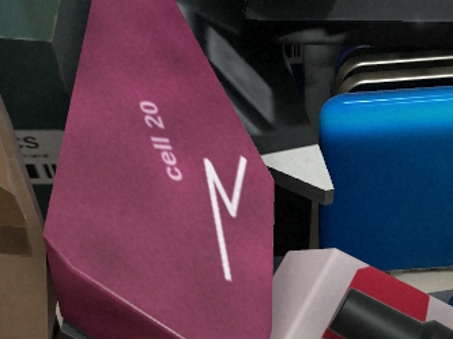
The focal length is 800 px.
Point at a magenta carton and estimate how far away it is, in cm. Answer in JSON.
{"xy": [187, 293], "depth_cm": 22.1}
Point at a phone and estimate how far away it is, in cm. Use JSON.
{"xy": [372, 81], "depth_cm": 27.9}
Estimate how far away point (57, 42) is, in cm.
24.9
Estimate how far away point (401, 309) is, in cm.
24.8
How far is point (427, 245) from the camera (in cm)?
31.1
